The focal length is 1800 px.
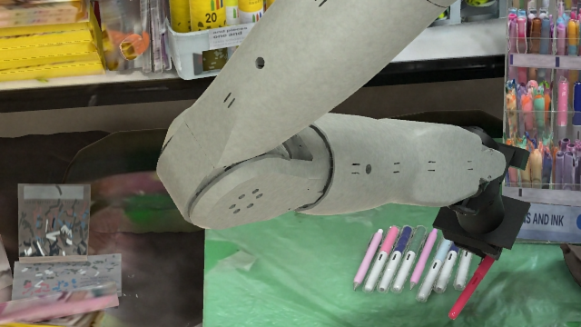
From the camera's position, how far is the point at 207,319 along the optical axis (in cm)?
231.9

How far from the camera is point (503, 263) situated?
94.22 inches

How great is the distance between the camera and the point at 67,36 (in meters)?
2.49

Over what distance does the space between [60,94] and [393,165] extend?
2.528 ft

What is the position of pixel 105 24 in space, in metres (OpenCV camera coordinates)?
(-0.256, -0.193, 2.498)

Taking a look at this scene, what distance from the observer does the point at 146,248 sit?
2.91 meters

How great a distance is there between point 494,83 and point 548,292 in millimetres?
923

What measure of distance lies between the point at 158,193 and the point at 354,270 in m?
0.65

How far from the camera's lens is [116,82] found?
8.225ft

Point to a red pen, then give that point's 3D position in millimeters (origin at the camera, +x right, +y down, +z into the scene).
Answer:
(466, 295), at (214, 161, 2195)

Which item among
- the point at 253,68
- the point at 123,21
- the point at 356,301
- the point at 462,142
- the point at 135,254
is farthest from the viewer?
the point at 135,254

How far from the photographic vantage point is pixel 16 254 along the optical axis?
9.489 feet

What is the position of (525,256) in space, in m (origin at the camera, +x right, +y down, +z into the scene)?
(0.313, 0.124, 2.405)

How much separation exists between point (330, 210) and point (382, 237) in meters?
0.60

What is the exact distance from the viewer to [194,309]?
9.214 ft

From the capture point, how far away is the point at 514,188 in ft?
7.80

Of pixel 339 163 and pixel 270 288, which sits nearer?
pixel 339 163

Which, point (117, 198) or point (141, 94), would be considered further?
point (117, 198)
